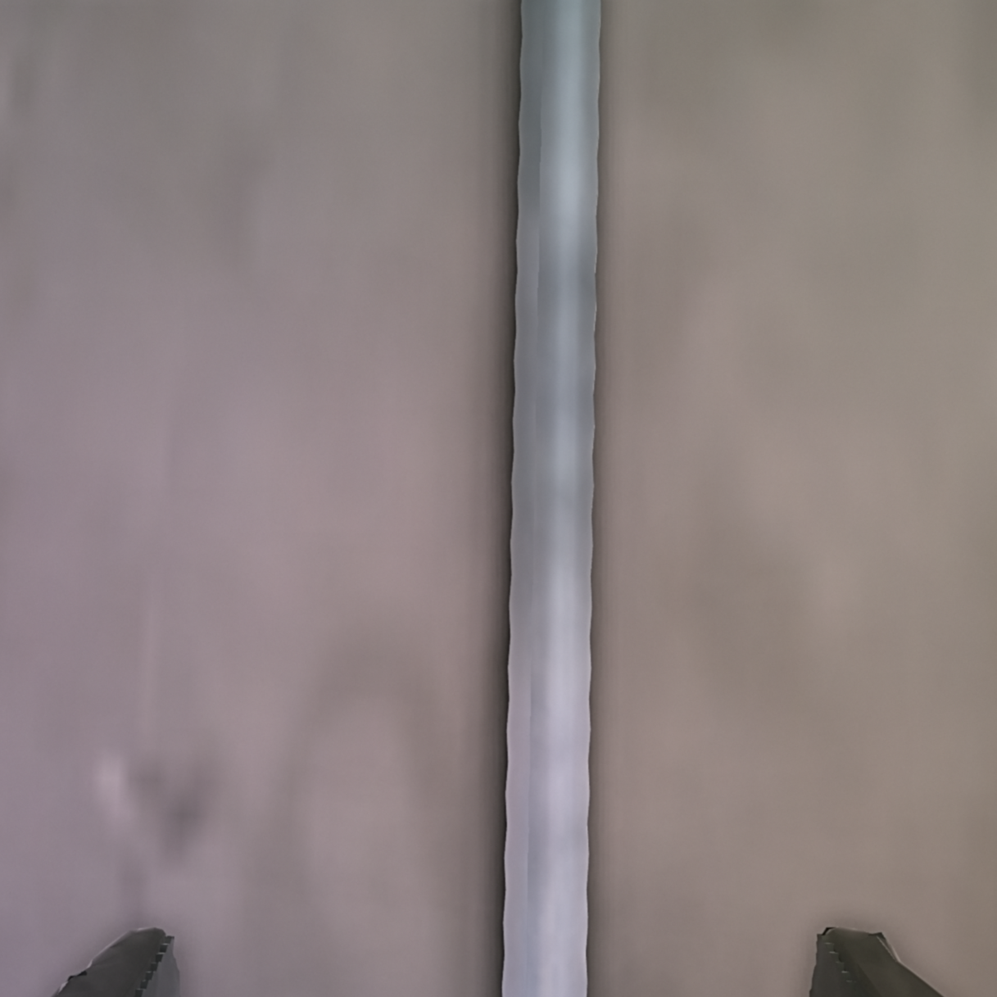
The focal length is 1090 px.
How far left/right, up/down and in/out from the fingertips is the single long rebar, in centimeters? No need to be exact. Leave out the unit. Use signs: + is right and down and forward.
+1, -2, +2

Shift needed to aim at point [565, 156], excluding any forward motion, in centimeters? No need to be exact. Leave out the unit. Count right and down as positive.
+1, -6

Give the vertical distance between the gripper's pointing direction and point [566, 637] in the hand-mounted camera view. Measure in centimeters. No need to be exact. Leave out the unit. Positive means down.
-2

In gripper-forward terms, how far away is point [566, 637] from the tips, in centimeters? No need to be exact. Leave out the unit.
2

